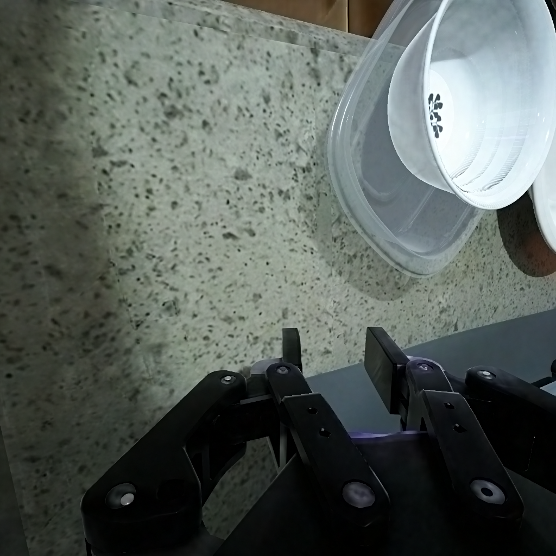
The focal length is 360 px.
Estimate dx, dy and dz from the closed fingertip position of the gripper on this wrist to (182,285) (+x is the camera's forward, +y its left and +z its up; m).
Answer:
(0.049, 0.082, 0.027)

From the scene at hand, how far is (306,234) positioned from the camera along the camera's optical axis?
258 mm

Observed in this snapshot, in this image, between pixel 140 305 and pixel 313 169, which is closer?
pixel 140 305

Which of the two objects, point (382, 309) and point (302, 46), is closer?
point (302, 46)

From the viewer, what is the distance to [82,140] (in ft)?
0.600

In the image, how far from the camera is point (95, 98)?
18.3 centimetres

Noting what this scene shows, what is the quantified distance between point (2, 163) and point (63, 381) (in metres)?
0.113

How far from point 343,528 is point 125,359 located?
0.176 metres

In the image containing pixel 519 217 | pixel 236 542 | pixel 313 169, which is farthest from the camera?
pixel 519 217

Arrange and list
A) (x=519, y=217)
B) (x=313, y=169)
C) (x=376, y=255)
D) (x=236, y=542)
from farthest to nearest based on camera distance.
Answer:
1. (x=519, y=217)
2. (x=376, y=255)
3. (x=313, y=169)
4. (x=236, y=542)

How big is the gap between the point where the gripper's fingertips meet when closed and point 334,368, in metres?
0.129

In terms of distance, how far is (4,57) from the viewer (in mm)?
163

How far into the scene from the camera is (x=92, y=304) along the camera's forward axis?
0.646 feet

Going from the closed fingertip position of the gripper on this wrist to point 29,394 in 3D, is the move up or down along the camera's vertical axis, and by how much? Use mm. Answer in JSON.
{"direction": "down", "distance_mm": 29}

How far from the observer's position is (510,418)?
0.393ft

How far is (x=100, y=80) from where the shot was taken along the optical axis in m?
0.183

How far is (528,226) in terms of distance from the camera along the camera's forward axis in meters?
0.400

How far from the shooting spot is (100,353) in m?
0.203

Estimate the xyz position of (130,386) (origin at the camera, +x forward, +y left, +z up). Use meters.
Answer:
(0.214, 0.087, -0.064)

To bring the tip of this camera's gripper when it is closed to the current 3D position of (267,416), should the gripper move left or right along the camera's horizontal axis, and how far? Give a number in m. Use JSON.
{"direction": "left", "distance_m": 0.028}

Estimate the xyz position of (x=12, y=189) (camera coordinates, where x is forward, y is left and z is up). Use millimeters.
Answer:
(172, 126, 42)

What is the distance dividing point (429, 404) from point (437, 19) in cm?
20.6

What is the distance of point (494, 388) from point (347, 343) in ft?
0.598

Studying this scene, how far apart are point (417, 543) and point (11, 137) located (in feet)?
0.701

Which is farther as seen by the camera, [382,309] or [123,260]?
[382,309]

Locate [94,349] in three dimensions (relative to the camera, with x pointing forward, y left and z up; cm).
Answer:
(20.1, 10.1, -4.0)

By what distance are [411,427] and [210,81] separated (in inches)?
7.98
